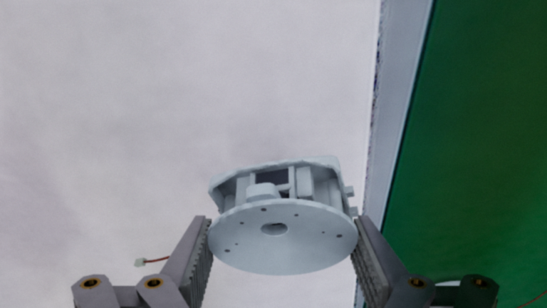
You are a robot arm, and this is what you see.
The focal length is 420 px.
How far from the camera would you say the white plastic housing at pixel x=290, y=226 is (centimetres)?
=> roughly 17.1 centimeters
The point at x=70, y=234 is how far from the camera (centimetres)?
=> roughly 29.3 centimeters
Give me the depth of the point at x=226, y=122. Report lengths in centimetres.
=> roughly 24.3 centimeters
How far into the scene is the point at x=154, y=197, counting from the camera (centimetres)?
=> roughly 27.6 centimeters
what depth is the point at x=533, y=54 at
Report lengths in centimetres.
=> roughly 23.8 centimeters
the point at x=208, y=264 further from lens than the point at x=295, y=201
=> yes
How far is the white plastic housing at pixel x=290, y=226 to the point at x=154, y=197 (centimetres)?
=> roughly 13.5 centimeters
